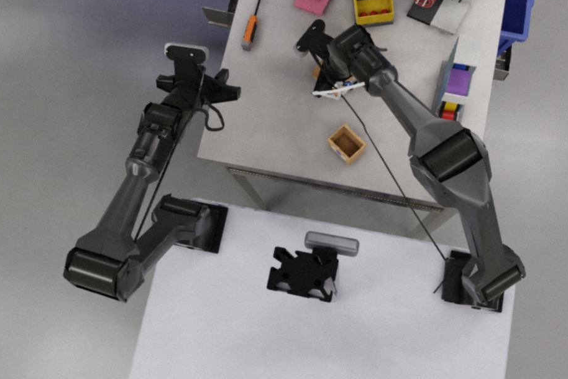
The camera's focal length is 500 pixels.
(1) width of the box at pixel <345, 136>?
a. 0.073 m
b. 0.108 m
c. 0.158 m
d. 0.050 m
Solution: a
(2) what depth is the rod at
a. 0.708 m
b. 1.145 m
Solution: b
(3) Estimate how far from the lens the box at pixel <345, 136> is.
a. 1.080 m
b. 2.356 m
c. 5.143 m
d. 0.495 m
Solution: a
